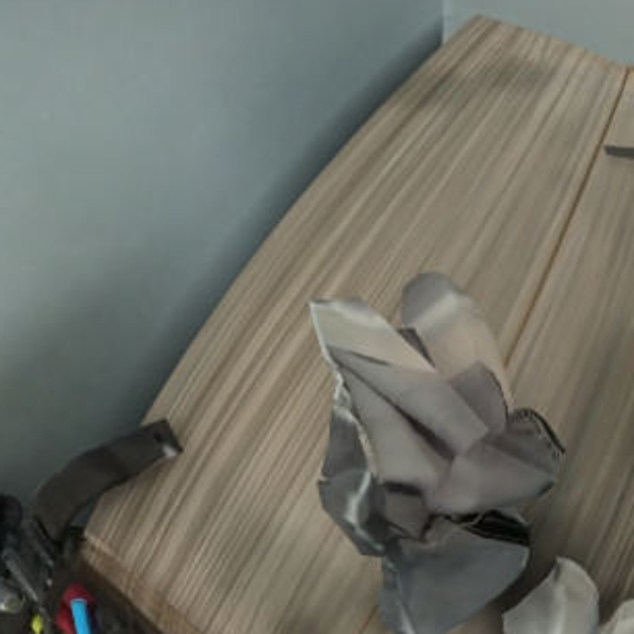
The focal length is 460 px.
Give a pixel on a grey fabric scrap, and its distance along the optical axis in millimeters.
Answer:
[427,483], 135 millimeters

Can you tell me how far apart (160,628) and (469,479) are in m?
0.153

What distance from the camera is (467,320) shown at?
16.5cm

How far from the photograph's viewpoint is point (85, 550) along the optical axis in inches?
7.71

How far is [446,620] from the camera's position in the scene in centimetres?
15.7

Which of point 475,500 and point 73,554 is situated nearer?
point 475,500

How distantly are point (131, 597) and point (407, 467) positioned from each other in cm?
14.9

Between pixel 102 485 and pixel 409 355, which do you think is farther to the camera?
pixel 102 485

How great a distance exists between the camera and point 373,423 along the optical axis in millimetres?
149

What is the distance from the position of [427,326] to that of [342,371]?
0.040m

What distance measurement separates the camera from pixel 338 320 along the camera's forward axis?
159mm

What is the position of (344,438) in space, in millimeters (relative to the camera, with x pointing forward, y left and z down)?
(159, -10, 43)

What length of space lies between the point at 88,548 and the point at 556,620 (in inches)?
8.69

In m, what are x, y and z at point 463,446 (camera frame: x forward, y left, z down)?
(0.140, -0.047, 0.042)

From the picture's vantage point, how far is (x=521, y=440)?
0.501 feet

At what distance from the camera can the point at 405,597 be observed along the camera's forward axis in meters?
0.155

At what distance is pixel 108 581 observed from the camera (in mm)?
182

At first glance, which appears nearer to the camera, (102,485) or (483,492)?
(483,492)
